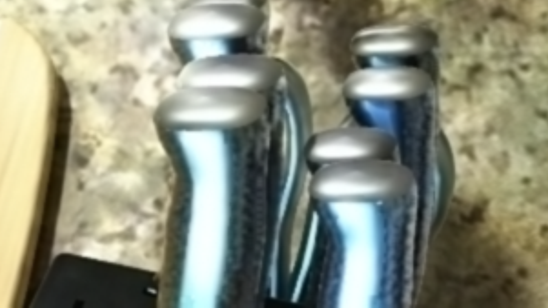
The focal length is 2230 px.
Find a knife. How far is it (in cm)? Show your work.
Position in the image: (210, 248)
Opposite edges: (171, 196), (265, 196)
Apparent size = 265 − 171 = 94 px
Real size ≈ 2.5 cm
Distance from the camera = focal length × real size / apparent size = 2230 × 2.5 / 94 = 59.3 cm
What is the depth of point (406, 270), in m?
0.582
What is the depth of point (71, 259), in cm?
72.8
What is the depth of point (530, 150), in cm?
90.3
